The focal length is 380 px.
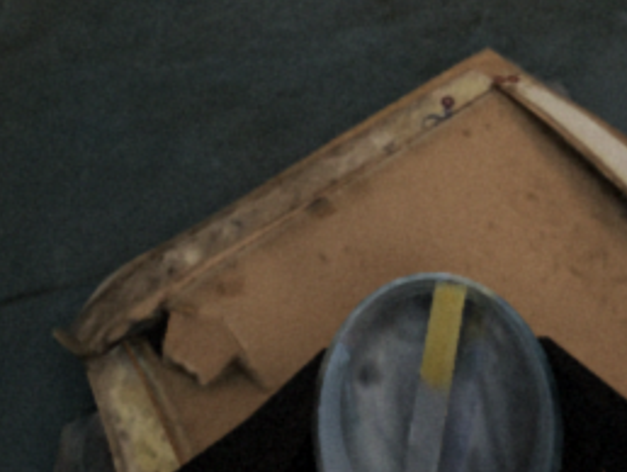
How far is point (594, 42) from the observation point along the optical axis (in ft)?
0.554

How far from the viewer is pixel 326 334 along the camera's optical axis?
163 millimetres

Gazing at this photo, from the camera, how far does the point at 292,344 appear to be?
0.165 m

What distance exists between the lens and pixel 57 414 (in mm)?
200

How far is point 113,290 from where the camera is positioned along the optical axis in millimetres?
177

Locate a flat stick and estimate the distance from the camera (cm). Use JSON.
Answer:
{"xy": [438, 344], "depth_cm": 9.5}

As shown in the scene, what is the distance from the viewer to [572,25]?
177 mm

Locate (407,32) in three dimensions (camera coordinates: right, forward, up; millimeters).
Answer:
(60, 213, 129)

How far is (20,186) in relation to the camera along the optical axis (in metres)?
0.252

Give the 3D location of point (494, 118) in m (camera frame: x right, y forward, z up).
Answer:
(0.092, 0.164, 0.058)

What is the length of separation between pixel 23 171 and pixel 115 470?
16.5 centimetres

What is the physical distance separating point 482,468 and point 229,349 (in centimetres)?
9.9

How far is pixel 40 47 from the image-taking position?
29.7 centimetres
